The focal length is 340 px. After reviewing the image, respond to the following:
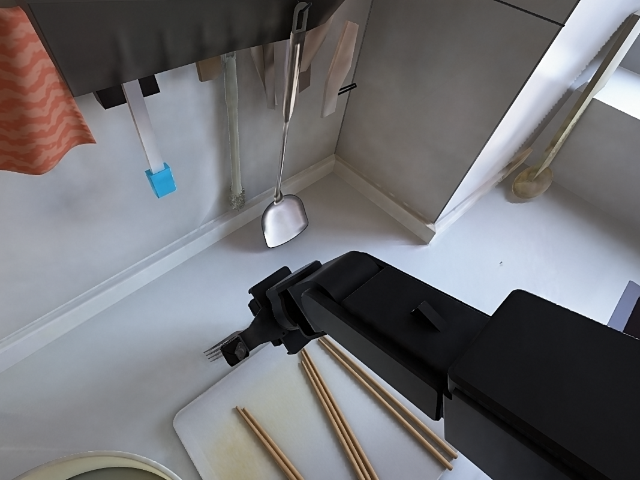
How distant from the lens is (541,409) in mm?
172

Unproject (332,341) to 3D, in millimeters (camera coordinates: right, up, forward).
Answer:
(18, -160, 541)

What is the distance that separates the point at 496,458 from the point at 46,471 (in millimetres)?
429

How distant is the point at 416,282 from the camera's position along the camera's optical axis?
0.963 feet

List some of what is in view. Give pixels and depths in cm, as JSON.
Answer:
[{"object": "white cutting board", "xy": [235, 455], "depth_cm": 42.8}, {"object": "silver hanging spatula", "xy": [284, 220], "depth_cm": 63.4}, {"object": "blue-headed utensil", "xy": [158, 179], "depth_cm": 37.9}, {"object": "hanging brush", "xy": [230, 95], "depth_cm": 43.5}]

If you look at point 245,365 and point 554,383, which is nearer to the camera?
point 554,383

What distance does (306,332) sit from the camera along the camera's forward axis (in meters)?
0.397

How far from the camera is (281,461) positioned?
0.429 m

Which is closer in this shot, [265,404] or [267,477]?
[267,477]

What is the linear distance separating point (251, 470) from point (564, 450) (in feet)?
1.251

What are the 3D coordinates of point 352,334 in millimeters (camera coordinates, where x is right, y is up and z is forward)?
(26, -77, 281)

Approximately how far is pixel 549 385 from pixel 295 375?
1.235 ft

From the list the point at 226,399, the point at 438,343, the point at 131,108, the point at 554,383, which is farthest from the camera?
the point at 226,399

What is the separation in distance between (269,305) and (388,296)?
0.196 m

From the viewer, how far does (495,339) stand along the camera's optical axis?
20.3cm

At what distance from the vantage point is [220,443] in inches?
17.04

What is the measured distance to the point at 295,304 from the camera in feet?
1.319

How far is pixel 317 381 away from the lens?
0.494 metres
